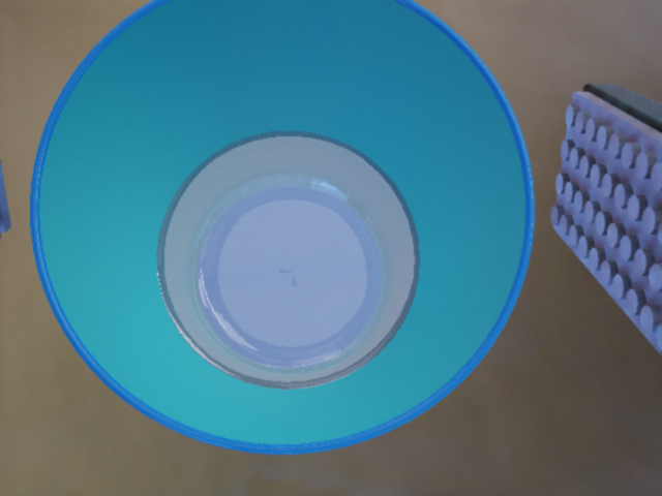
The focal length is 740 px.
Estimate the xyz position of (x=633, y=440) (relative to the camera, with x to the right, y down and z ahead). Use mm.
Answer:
(78, 50, 191)

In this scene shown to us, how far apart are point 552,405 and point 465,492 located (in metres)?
0.03

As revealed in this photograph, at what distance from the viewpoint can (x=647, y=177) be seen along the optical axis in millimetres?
84

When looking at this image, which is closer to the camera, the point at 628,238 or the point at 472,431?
the point at 628,238

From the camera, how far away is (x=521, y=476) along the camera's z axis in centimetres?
18.8

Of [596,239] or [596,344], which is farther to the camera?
[596,344]

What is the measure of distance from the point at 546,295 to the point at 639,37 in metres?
0.08

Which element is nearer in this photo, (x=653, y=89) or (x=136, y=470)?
(x=136, y=470)

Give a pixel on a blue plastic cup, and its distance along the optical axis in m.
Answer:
(319, 250), 0.166 m

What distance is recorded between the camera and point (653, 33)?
213mm

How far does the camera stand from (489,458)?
18.9 centimetres

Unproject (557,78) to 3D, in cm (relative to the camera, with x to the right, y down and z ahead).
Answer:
(6.4, -4.8, 20.9)

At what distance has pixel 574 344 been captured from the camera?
195 millimetres

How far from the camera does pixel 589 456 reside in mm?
190

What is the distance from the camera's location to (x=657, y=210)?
0.08 m

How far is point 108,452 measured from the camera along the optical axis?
0.605ft

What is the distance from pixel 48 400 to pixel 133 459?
26 millimetres
